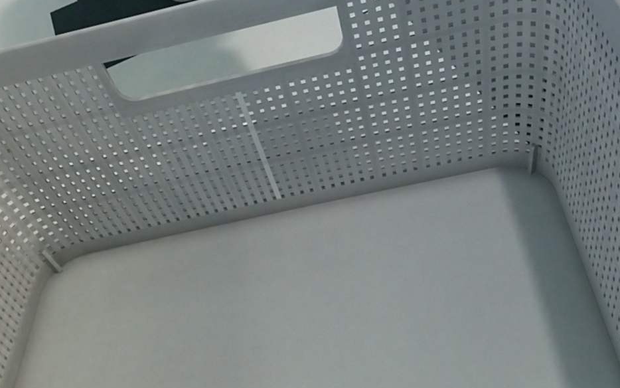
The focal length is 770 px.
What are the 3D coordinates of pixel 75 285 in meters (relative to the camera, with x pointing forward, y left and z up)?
(0.400, 0.121, -0.047)

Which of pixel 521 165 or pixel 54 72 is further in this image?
pixel 521 165

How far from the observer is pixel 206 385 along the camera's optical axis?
33.5 cm

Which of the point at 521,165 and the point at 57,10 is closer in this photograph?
the point at 521,165

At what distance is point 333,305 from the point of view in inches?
13.63

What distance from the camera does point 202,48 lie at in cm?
53.9

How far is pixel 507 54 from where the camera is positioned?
166.0 centimetres

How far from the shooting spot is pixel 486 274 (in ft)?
1.10

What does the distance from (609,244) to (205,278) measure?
18.9 cm

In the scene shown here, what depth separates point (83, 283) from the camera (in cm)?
40.0

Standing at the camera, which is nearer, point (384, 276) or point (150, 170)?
point (384, 276)

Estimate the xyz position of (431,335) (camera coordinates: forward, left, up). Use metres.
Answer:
(0.321, -0.051, -0.059)

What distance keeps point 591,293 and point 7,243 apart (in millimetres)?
277

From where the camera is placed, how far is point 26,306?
38.8 centimetres

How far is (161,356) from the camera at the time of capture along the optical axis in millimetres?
352

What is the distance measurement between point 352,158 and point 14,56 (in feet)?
0.52

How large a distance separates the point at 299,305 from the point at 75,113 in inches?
5.35

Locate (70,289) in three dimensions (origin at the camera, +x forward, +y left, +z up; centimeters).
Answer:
(39.9, 12.3, -4.9)

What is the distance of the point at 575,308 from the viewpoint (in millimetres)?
312

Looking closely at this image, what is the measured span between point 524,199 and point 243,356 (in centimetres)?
14.8

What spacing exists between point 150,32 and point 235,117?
55 mm

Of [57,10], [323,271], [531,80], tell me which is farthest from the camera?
[57,10]

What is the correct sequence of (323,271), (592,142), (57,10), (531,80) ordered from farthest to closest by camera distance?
(57,10), (323,271), (531,80), (592,142)
